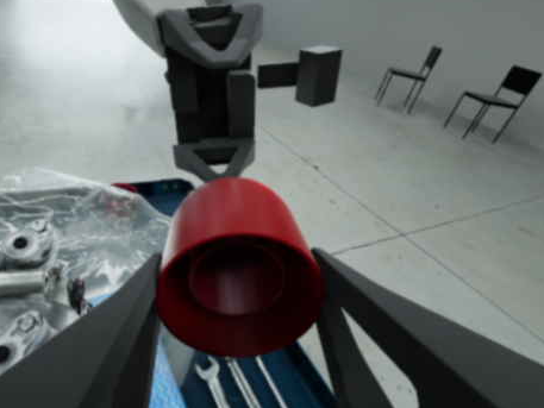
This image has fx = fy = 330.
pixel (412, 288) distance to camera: 185.6 cm
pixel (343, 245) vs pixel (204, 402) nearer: pixel (204, 402)
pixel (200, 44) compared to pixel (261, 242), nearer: pixel (261, 242)
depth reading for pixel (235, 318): 13.7 cm
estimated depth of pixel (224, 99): 27.1 cm
